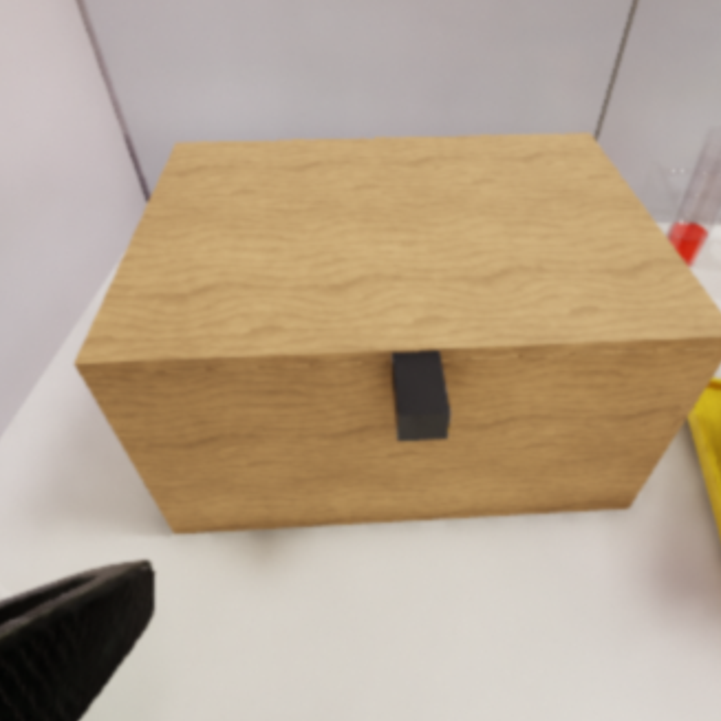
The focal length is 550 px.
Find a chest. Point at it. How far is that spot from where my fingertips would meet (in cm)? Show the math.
Where the fingertips would meet: at (433, 596), depth ≈ 9.0 cm
Chest: at (541, 289), depth ≈ 23.1 cm
Ahead = object depth − fingertip depth = 23.1 − 9.0 = 14.1 cm
Right of the fingertips ≈ 5.7 cm
Down from the fingertips ≈ -6.5 cm
Straight-line distance = √(ahead² + right² + down²) = √(14.1² + 5.7² + (-6.5)²) = 16.5 cm
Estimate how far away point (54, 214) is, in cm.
38.2
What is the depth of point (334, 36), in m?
0.415
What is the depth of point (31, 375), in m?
0.366
